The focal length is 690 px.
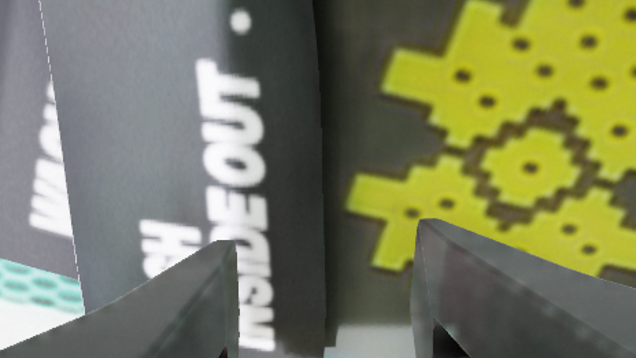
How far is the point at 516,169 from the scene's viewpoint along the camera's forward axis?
117 millimetres

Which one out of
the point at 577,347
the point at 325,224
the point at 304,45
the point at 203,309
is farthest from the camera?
the point at 325,224

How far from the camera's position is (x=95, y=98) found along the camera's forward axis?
9.8 cm

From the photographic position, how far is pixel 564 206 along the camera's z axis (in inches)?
4.73

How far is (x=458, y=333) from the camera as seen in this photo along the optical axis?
0.220 feet

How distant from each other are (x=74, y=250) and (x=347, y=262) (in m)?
0.047

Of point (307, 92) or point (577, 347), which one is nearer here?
point (577, 347)

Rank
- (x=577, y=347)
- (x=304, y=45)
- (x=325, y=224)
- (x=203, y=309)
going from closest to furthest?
1. (x=577, y=347)
2. (x=203, y=309)
3. (x=304, y=45)
4. (x=325, y=224)

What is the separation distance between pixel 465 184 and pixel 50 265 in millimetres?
71

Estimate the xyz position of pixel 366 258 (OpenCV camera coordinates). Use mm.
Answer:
(9, 14, 124)

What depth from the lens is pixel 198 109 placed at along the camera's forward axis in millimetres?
100

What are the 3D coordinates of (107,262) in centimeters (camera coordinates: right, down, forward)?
(-3.4, 1.4, 11.1)

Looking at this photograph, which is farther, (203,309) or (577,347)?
(203,309)

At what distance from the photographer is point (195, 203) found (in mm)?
107

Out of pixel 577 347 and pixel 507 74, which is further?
pixel 507 74

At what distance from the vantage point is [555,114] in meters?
0.113

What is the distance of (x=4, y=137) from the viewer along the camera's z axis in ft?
0.337

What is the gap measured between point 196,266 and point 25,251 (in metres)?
0.055

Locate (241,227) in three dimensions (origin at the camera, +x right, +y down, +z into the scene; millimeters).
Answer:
(-12, 8, 109)

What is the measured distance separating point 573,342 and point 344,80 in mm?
72

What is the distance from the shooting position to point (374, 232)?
0.398ft
